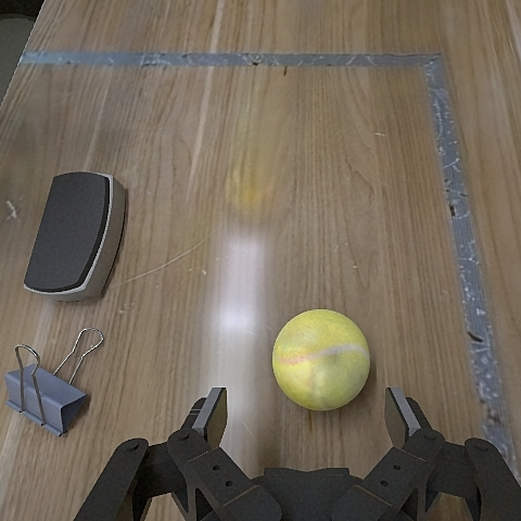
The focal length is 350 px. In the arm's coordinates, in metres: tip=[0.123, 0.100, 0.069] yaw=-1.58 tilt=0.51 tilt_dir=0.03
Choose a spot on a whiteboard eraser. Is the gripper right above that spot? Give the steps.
Whiteboard eraser: pixel (74, 219)
Spot straight below the gripper: (306, 396)
Error right in the picture: about -0.192 m
Error up in the picture: about 0.135 m
Picture right, in the arm's axes = (cos(yaw), sin(yaw)) = (cos(-1.58), sin(-1.58)) = (-0.009, -1.000)
Picture up, in the arm's axes = (-sin(yaw), cos(yaw)) = (1.000, -0.009)
Move = error right * picture right + error up * picture up = -0.192 * (-0.009, -1.000) + 0.135 * (1.000, -0.009) = (0.137, 0.191) m
Target = tip + move = (0.123, 0.100) + (0.137, 0.191) = (0.260, 0.291) m
Distance to move = sqrt(0.137^2 + 0.191^2) = 0.235 m
Lined up (within 0.02 m)? 0.235 >= 0.02, so no
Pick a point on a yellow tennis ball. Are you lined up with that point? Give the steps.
Yellow tennis ball: pixel (333, 376)
Spot straight below the gripper: (306, 396)
Error right in the picture: about 0.016 m
Error up in the picture: about 0.011 m
Picture right, in the arm's axes = (cos(yaw), sin(yaw)) = (cos(-1.58), sin(-1.58)) = (-0.009, -1.000)
Picture up, in the arm's axes = (-sin(yaw), cos(yaw)) = (1.000, -0.009)
Move = error right * picture right + error up * picture up = 0.016 * (-0.009, -1.000) + 0.011 * (1.000, -0.009) = (0.011, -0.016) m
Target = tip + move = (0.123, 0.100) + (0.011, -0.016) = (0.134, 0.084) m
Distance to move = sqrt(0.011^2 + (-0.016)^2) = 0.019 m
Lined up (within 0.02 m)? 0.019 < 0.02, so yes
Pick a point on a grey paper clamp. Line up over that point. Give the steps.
Grey paper clamp: pixel (55, 397)
Spot straight below the gripper: (306, 396)
Error right in the picture: about -0.177 m
Error up in the picture: about -0.002 m
Picture right, in the arm's axes = (cos(yaw), sin(yaw)) = (cos(-1.58), sin(-1.58)) = (-0.009, -1.000)
Picture up, in the arm's axes = (-sin(yaw), cos(yaw)) = (1.000, -0.009)
Move = error right * picture right + error up * picture up = -0.177 * (-0.009, -1.000) + (-0.002) * (1.000, -0.009) = (0.000, 0.177) m
Target = tip + move = (0.123, 0.100) + (0.000, 0.177) = (0.123, 0.277) m
Distance to move = sqrt(0.000^2 + 0.177^2) = 0.177 m
Lined up before moving (within 0.02 m)? 0.177 >= 0.02, so no
